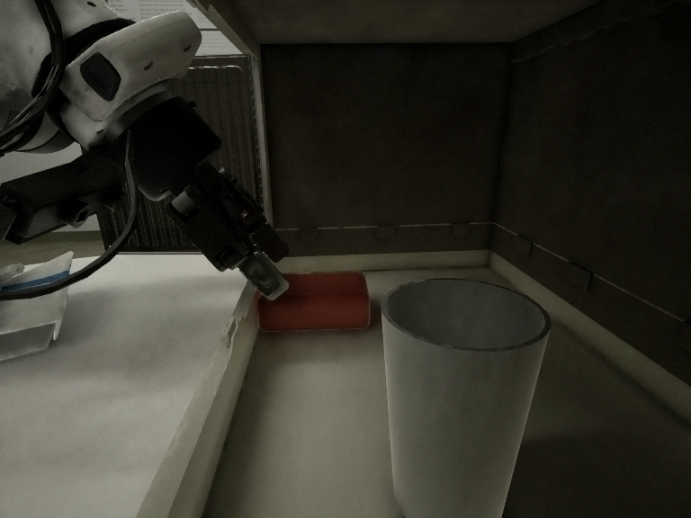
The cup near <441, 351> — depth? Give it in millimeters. 129
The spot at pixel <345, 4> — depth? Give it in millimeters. 277
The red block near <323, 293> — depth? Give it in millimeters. 334
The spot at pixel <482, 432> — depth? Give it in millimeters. 139
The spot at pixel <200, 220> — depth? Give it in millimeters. 255
